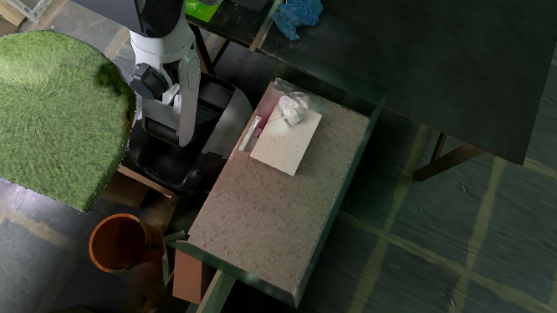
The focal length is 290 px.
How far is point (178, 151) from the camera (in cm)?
177.4
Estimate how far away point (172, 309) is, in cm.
177.6
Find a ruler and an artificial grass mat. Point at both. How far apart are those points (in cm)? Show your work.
Ruler: at (260, 34), depth ≈ 131.4 cm
Artificial grass mat: at (39, 84), depth ≈ 127.5 cm
Difference across the image ≈ 99.5 cm
Depth difference = 131.4 − 127.5 = 3.9 cm
Straight-line distance = √(difference across the image² + depth difference²) = √(99.5² + 3.9²) = 99.6 cm
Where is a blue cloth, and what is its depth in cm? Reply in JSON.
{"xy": [305, 8], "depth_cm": 132.4}
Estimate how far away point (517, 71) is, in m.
1.320
